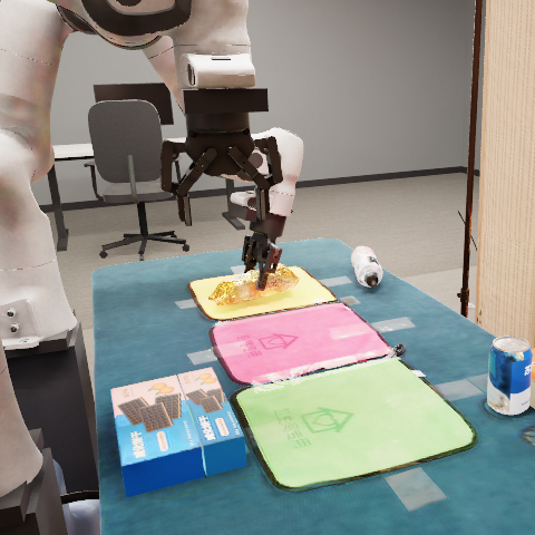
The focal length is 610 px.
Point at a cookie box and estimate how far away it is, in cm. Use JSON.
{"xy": [215, 419], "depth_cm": 81.0}
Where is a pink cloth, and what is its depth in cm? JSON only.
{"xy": [279, 353], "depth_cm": 109.4}
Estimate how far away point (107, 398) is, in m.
0.96
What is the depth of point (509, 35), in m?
1.94
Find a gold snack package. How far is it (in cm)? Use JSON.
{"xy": [225, 294], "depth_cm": 129.6}
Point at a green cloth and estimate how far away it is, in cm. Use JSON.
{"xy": [376, 410], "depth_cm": 89.8}
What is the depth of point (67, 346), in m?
1.15
